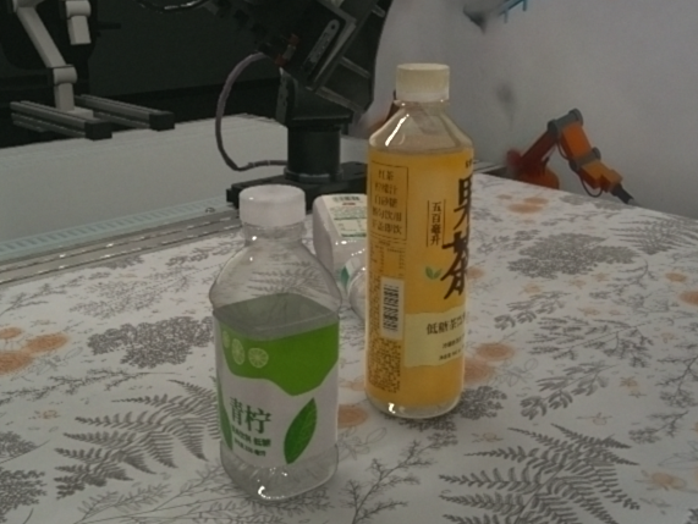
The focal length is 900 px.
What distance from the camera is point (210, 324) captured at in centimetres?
70.9

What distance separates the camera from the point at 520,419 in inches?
22.22

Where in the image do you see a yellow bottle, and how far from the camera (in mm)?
[412,244], 523 mm

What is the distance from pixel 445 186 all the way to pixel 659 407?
0.210 m

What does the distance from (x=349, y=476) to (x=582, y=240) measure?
1.663 feet

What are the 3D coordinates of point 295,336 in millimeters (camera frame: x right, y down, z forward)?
(-27, 37, 449)

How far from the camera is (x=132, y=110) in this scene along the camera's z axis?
4.986 ft

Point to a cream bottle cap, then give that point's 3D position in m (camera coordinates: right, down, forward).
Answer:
[428, 73], at (0.045, -0.105, 0.508)

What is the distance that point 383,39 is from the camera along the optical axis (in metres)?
1.377

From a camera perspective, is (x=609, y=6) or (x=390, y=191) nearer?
(x=390, y=191)

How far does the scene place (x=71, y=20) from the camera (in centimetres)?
148.8

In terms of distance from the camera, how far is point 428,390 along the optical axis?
553 millimetres

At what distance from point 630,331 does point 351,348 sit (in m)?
0.218

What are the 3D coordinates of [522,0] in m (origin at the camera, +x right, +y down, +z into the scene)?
(0.226, -0.341, 1.184)

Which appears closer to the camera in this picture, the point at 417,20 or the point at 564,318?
the point at 564,318

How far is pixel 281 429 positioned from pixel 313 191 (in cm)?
59.2

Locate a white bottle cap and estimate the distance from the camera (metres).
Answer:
(254,203), 0.439 metres

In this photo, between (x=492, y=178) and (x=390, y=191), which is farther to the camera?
(x=492, y=178)

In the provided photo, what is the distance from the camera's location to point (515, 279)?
2.663ft

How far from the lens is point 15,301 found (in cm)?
75.6
